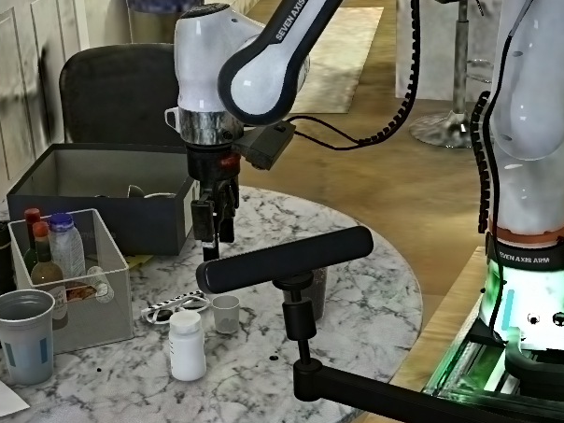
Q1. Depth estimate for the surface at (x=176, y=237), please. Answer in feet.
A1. I'd estimate 6.7 ft.

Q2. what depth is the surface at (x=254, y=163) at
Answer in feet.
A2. Depth: 4.9 ft.

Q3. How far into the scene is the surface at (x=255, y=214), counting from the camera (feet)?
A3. I'd estimate 7.3 ft.

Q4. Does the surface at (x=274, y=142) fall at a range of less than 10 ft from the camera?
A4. yes

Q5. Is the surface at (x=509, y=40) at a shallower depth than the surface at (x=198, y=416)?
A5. yes

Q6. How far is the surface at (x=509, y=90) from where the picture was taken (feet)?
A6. About 4.6 ft.

